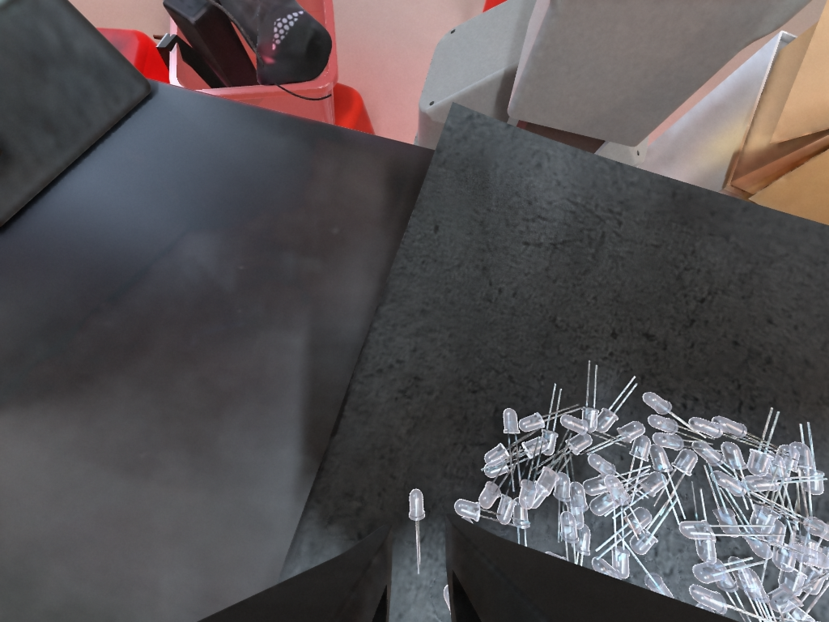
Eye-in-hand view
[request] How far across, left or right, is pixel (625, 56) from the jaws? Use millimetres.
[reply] Right by 190 millimetres
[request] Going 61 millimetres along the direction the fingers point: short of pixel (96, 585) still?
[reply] No
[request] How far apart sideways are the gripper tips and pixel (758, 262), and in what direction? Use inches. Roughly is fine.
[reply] Right by 6 inches
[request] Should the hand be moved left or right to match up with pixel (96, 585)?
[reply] Left
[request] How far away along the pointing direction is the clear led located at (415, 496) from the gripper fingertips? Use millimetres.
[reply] Around 13 millimetres
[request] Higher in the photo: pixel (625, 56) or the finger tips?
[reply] Pixel (625, 56)
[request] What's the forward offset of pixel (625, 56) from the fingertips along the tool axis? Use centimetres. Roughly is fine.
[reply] Around 12 centimetres
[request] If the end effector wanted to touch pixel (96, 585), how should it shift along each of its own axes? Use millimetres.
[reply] Left by 124 millimetres, then down by 33 millimetres, then forward by 29 millimetres
